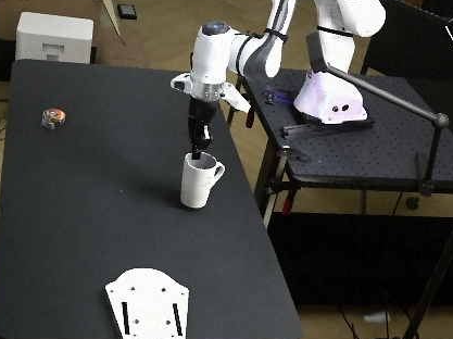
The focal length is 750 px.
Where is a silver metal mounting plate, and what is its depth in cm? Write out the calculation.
Pixel: (153, 319)
Edges: (113, 318), (186, 318)
Apparent span = 186 - 113 = 73 px
True span: about 16.0 cm
Depth = focal length * true span / apparent span = 750 * 16.0 / 73 = 164.4 cm
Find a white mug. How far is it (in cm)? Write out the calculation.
Pixel: (199, 176)
Edges: (182, 202), (209, 155)
Apparent span = sqrt((209 - 182)^2 + (202 - 155)^2) = 54 px
True span: about 14.3 cm
Depth = focal length * true span / apparent span = 750 * 14.3 / 54 = 198.6 cm
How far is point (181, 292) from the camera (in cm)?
169.3
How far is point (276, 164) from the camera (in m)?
2.39
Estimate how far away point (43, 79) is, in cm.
248.4
